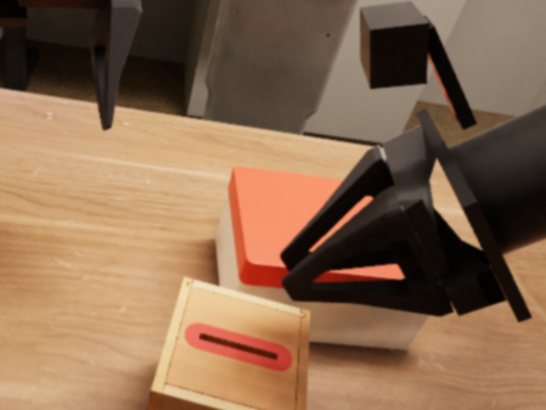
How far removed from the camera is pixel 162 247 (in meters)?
0.50

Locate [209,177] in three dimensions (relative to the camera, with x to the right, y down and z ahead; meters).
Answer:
(-0.066, -0.029, 0.596)

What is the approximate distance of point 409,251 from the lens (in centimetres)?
28.1

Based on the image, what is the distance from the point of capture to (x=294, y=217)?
44.7 centimetres

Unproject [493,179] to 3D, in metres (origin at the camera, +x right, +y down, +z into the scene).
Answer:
(0.094, -0.011, 0.264)

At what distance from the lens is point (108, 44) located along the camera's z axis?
349 mm

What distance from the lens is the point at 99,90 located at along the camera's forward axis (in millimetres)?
377

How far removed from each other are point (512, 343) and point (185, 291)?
0.32m

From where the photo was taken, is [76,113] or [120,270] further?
[76,113]

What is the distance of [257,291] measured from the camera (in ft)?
1.36

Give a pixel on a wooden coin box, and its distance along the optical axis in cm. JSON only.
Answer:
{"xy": [223, 403], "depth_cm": 29.7}

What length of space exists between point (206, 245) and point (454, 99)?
301mm

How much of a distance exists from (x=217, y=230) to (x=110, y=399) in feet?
0.66

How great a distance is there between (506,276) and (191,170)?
0.39 meters

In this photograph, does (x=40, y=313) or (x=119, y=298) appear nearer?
(x=40, y=313)

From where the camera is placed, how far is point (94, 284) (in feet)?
1.46

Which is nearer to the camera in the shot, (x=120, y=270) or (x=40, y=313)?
(x=40, y=313)

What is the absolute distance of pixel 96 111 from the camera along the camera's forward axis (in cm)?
63.5
